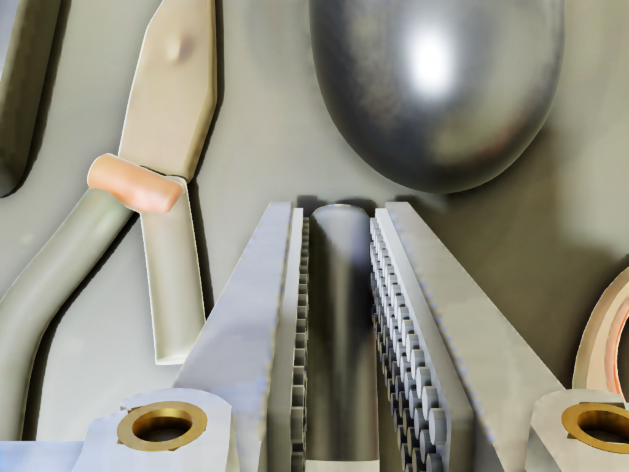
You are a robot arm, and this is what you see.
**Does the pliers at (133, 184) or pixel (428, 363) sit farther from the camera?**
The pliers at (133, 184)

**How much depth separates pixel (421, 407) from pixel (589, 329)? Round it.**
Approximately 0.06m

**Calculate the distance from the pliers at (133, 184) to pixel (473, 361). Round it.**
Approximately 0.10m

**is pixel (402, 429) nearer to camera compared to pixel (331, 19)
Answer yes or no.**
Yes

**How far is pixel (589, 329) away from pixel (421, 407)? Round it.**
Approximately 0.08m

